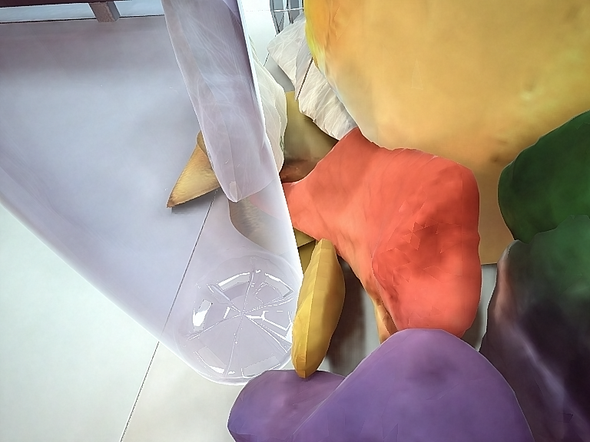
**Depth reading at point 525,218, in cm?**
approximately 8.5 centimetres

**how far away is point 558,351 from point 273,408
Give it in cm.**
approximately 7.7 centimetres

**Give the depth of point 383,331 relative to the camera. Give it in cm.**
approximately 11.9 centimetres

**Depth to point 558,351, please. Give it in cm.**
approximately 7.9 centimetres

